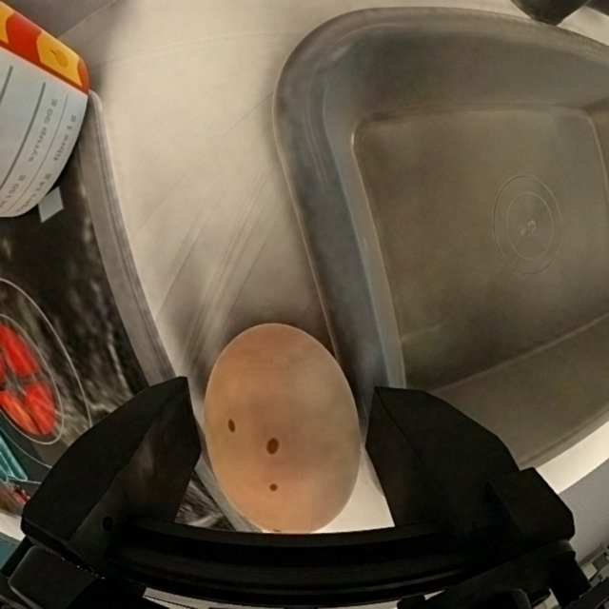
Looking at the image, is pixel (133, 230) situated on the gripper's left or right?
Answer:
Pixel (133, 230) lies to the gripper's left.
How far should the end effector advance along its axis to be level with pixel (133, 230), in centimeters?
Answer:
Along where the gripper points, the separation between its tips and pixel (133, 230) is 1.5 centimeters.
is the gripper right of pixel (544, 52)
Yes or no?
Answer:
No
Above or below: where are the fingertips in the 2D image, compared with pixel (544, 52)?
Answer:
The fingertips appear below pixel (544, 52) in the 2D image.
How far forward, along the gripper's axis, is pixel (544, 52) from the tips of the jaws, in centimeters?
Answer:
Looking down the gripper's axis, the fingertips are behind pixel (544, 52) by 1.8 centimeters.
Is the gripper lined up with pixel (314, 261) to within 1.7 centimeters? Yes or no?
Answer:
No
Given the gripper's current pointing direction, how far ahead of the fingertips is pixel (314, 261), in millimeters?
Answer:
The remaining forward travel before the fingers are even with pixel (314, 261) is 11 millimeters.
